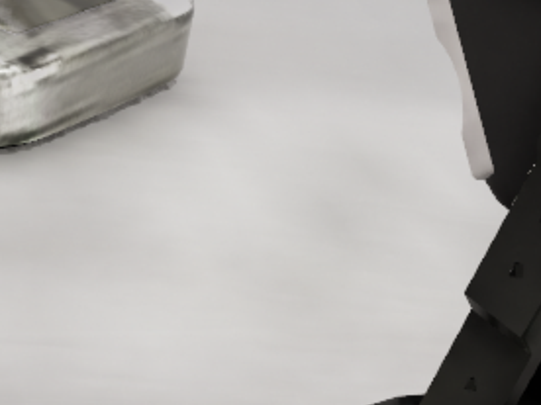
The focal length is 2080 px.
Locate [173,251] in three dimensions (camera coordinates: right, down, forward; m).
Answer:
(-0.025, 0.013, 0.546)

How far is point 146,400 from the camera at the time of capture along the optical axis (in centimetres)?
46.7

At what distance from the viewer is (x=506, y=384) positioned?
0.998 feet

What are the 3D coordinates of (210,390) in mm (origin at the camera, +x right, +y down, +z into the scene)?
(-14, 43, 479)

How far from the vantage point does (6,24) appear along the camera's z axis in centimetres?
60.3

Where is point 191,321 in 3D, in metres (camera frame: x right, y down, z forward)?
(-0.019, 0.029, 0.510)

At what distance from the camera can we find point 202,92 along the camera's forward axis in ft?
2.19

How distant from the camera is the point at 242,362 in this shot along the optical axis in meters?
0.50

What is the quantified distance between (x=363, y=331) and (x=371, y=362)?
0.02m

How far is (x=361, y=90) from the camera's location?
0.70m

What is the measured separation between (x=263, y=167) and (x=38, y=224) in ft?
0.32

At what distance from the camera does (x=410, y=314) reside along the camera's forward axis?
0.54m

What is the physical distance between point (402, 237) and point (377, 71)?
14.8cm

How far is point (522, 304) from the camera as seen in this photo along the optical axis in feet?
0.97

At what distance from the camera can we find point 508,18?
30.5 centimetres
